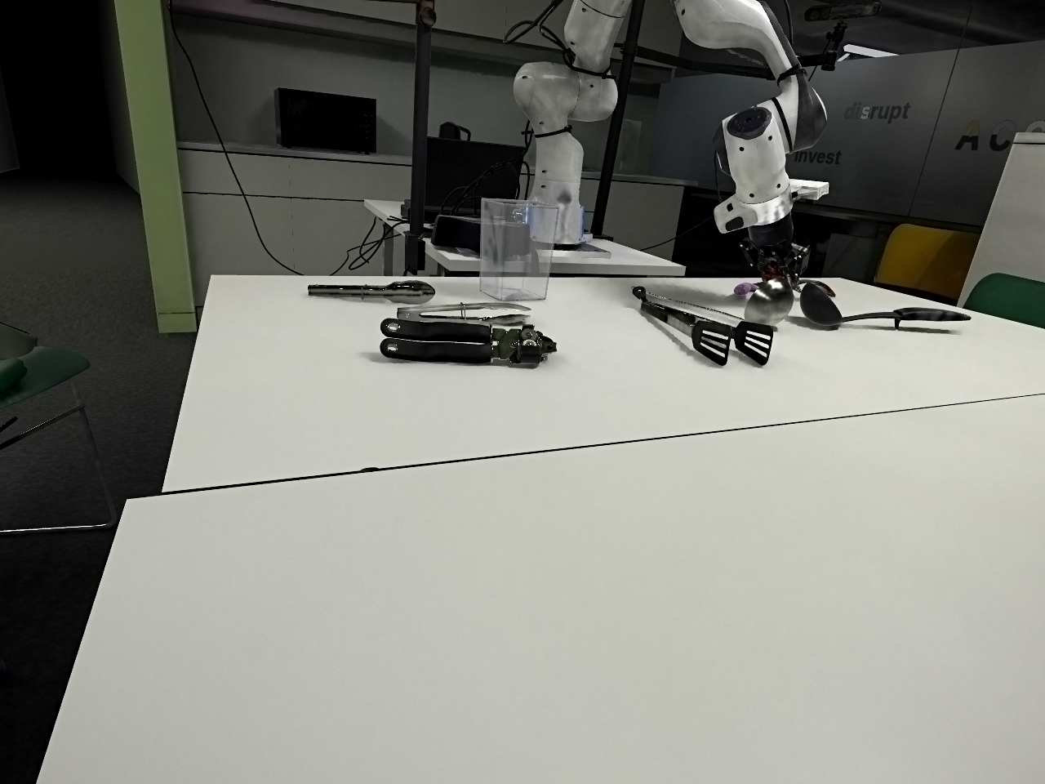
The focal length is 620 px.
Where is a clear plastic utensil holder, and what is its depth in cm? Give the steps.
Position in the image: (527, 262)
Opposite edges: (480, 248), (552, 252)
Size in pixels = sqrt((552 - 480)^2 + (252 - 248)^2) = 72 px
Real size: about 13.0 cm
Distance from the camera = focal length * real size / size in pixels = 620 * 13.0 / 72 = 111.9 cm
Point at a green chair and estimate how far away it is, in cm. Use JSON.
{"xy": [38, 367], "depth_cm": 129.6}
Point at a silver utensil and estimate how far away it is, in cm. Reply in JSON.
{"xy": [413, 314], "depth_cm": 88.1}
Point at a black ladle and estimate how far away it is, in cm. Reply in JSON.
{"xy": [820, 310], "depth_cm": 105.4}
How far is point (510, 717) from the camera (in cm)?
28.2
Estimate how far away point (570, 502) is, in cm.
46.2
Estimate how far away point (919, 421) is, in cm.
68.4
